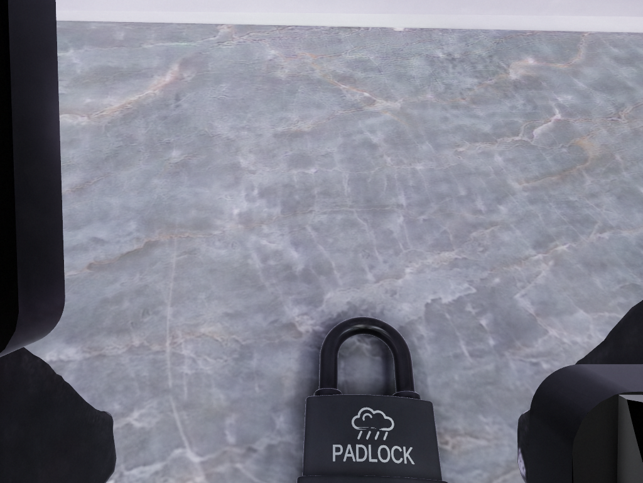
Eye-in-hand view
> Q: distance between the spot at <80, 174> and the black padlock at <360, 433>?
Measured point to point, the spot at <80, 174> and the black padlock at <360, 433> are 8.7 inches apart.
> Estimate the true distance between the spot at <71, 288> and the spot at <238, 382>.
The segment joining the spot at <71, 288> and the spot at <238, 382> has a length of 4.0 inches.
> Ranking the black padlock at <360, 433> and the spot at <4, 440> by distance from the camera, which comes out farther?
Out of the black padlock at <360, 433> and the spot at <4, 440>, the one further from the camera is the black padlock at <360, 433>.
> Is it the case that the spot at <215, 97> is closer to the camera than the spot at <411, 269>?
no
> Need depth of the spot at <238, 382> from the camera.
The spot at <238, 382> appears at a camera distance of 8.2 inches.
